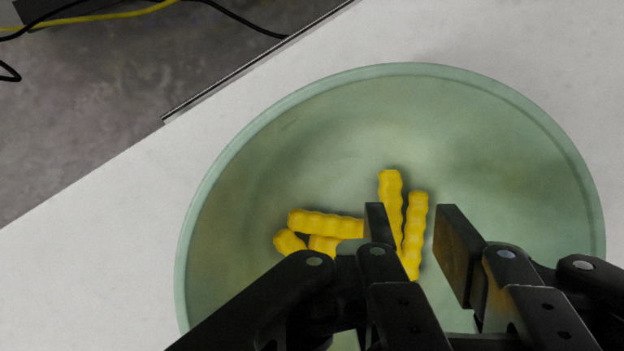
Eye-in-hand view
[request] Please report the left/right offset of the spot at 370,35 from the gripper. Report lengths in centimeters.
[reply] left by 1.1 cm
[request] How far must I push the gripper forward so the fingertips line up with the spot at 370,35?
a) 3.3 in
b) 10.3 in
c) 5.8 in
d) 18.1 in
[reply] a
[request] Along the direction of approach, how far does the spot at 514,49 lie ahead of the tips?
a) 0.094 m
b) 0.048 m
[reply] a
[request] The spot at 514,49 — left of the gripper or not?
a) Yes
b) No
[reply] b
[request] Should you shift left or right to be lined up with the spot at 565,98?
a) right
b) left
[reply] a
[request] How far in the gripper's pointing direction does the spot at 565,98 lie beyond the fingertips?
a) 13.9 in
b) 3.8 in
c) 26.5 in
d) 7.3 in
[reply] b
